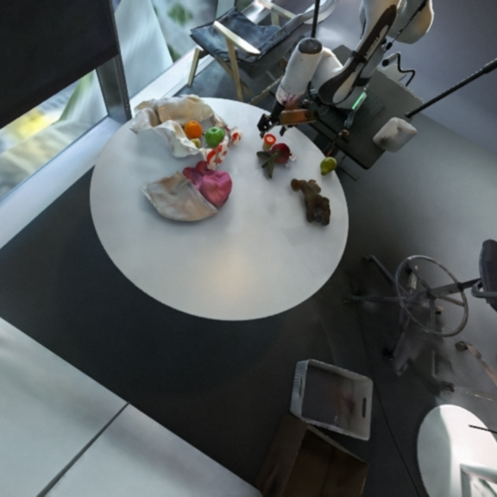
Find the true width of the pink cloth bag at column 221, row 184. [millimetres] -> 171
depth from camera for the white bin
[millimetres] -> 1497
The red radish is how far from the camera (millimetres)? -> 1060
